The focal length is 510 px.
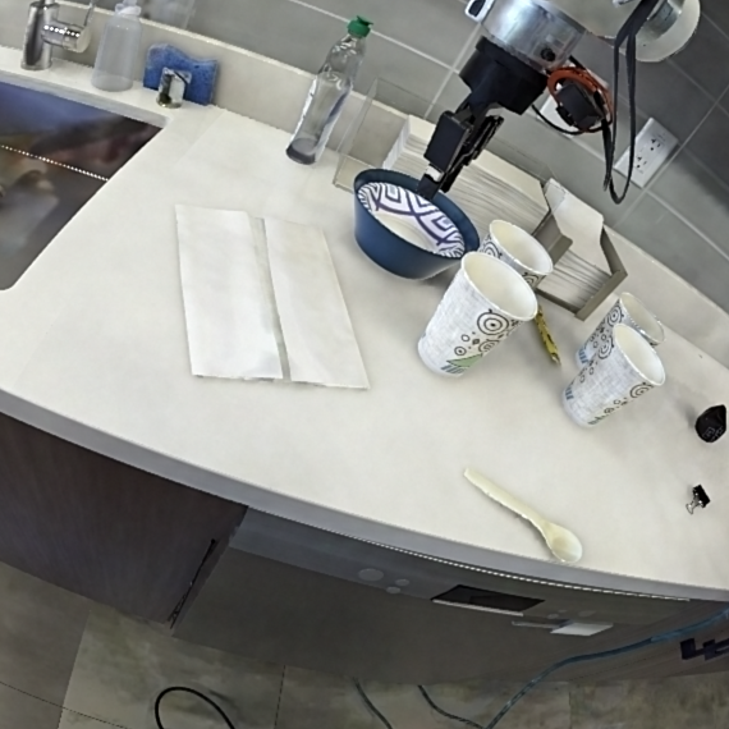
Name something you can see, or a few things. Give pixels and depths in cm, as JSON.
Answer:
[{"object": "coffee cup", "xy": [457, 326], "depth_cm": 47.7}, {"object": "blue bowl", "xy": [407, 258], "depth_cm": 56.4}, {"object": "folded paper towel", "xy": [284, 328], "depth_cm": 46.8}]

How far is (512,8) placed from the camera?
1.143 feet

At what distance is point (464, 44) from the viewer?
62.9cm

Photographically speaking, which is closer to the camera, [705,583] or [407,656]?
[705,583]

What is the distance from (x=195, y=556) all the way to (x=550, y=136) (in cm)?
78.4

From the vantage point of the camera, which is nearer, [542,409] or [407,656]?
[542,409]

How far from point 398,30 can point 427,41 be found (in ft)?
0.151

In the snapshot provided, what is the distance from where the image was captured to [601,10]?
26.1 cm

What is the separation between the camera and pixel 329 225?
24.26 inches

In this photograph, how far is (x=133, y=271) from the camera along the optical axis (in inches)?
17.14

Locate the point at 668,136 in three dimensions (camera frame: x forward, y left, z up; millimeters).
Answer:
(679, -507, 375)

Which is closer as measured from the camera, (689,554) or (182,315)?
(182,315)

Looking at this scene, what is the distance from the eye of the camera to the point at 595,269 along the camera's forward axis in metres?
0.709

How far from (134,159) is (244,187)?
145 mm

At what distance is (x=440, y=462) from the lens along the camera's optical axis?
45.5 centimetres

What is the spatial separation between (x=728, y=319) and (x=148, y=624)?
1.447 metres

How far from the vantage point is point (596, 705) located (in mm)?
1256

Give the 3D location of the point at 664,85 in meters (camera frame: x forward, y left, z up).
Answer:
(0.621, -0.480, 0.439)
